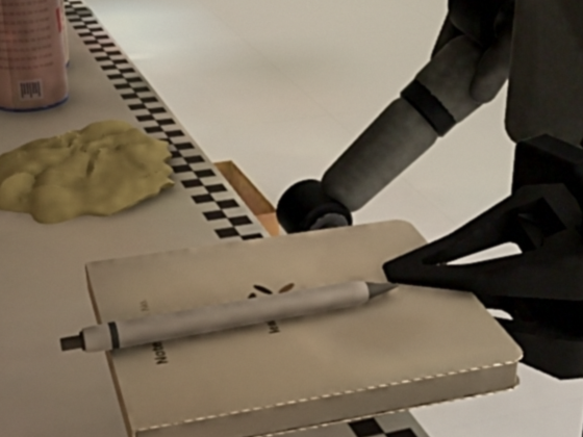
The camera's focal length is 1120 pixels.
Measured from the camera, the closer of the spot at pixel (x=42, y=203) and the grey pen near (x=132, y=333) is the grey pen near (x=132, y=333).
Looking through the camera, the spot at pixel (x=249, y=389) is about 378 millimeters away.
The z-distance from the camera to the olive-yellow cloth near (x=96, y=179) is 754 millimeters.
The pale pink can near (x=25, y=81) is at a depth of 885 millimeters.
The camera's distance to the beige rectangular slab near (x=349, y=382) comes out to 381 millimeters.
Of the spot at pixel (x=334, y=246) and the spot at pixel (x=495, y=24), the shallower in depth is the spot at pixel (x=334, y=246).
Of the spot at pixel (x=416, y=387) and the spot at pixel (x=54, y=66), the one in front from the camera's view is the spot at pixel (x=416, y=387).
The distance from the camera to the spot at pixel (x=582, y=200) is 520 millimeters.
